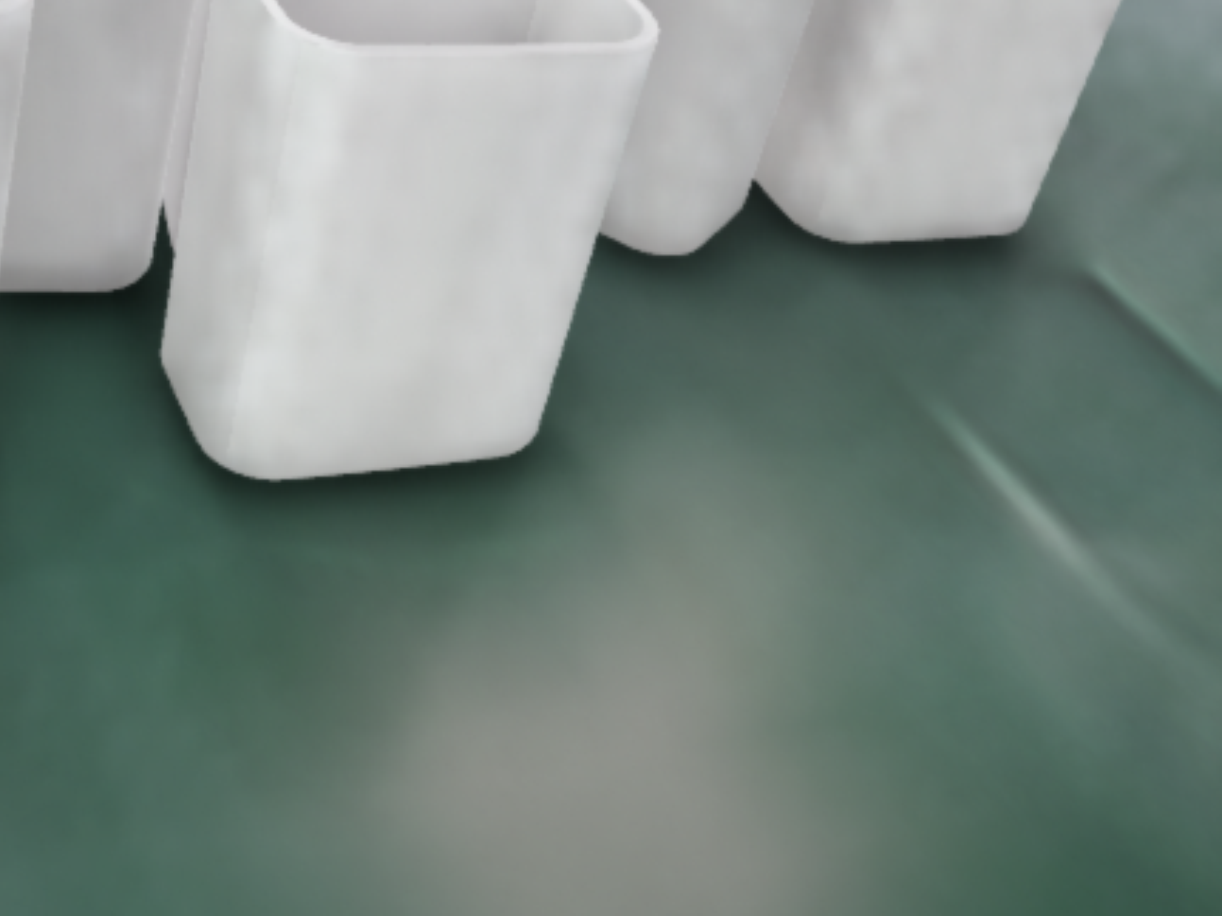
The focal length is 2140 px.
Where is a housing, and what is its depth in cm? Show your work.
Location: (367, 219)
Opposite edges: (187, 169), (597, 228)
Apparent span = √((597 − 187)² + (228 − 169)²) = 414 px
Actual span ≈ 4.4 cm
Distance = focal length × actual span ÷ apparent span = 2140 × 4.4 ÷ 414 = 22.7 cm
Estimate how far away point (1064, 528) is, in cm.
25.7
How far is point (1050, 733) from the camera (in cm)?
22.6
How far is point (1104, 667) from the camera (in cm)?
23.7
